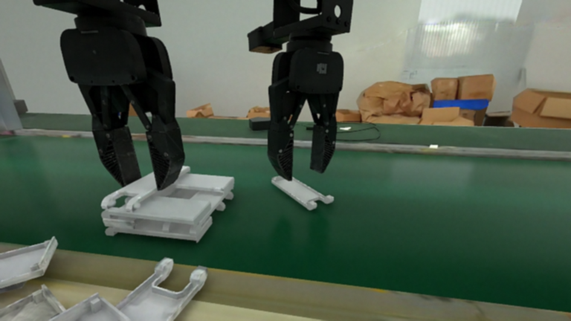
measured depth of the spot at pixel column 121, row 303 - 5.6in.
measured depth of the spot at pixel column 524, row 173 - 16.9in.
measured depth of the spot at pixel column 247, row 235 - 9.8in.
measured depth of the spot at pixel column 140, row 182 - 10.8in.
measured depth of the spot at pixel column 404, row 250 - 9.0in.
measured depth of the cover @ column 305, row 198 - 12.8in.
